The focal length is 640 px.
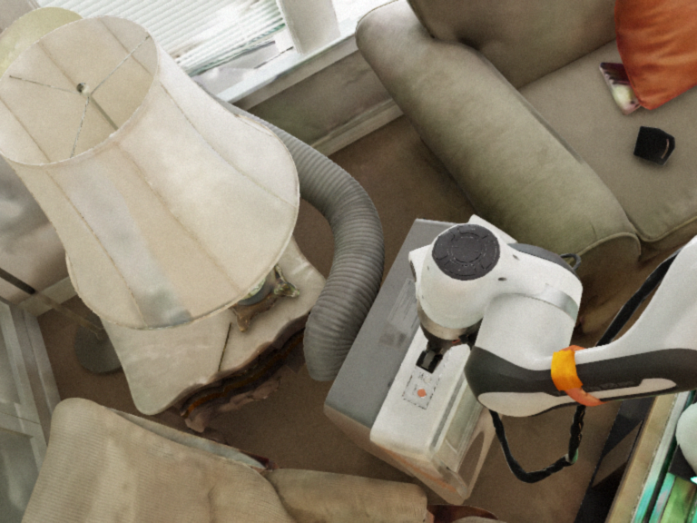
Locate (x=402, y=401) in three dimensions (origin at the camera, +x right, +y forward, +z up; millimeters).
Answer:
(98, 1165, -256)

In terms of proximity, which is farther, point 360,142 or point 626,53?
point 360,142

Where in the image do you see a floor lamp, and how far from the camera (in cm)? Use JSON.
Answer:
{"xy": [88, 338], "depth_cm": 222.9}

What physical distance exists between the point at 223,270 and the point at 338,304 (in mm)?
439

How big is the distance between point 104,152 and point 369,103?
5.107 ft

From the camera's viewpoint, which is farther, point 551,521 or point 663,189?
point 551,521

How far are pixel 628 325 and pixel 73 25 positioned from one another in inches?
66.92

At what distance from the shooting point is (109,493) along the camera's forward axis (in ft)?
3.484

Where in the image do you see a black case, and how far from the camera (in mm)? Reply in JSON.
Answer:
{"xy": [655, 142], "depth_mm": 1626}

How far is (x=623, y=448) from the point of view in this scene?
139.8 centimetres

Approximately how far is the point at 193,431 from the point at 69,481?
2.338 feet

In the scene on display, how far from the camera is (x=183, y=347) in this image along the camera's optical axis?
5.170 ft

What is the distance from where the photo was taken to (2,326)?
6.938ft

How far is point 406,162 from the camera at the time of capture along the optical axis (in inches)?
92.21

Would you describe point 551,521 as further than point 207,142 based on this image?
Yes

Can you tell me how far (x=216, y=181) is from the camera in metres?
1.046

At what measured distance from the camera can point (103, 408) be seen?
3.626ft

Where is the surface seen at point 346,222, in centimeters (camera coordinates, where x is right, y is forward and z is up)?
(-0.6, 161.2, 10.0)

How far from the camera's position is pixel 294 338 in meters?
1.665
